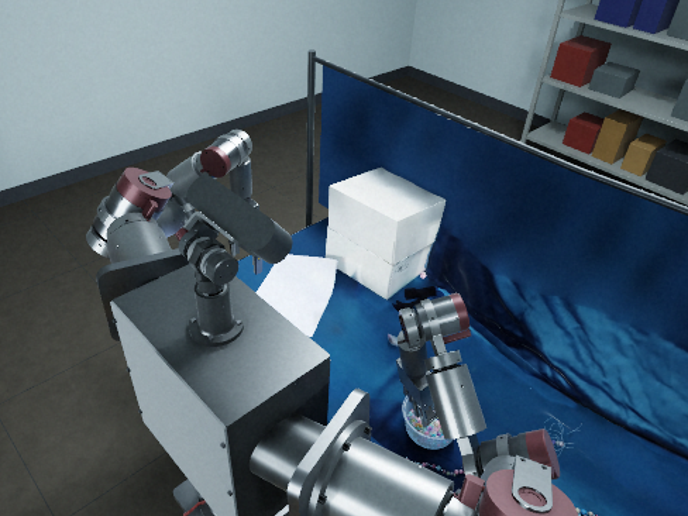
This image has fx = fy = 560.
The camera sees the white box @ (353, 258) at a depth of 1.6 m.
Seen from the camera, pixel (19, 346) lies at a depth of 2.4 m.
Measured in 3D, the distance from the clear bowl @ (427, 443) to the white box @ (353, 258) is 0.6 m.
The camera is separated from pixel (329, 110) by 1.8 m.
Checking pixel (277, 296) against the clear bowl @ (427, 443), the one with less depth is the clear bowl @ (427, 443).
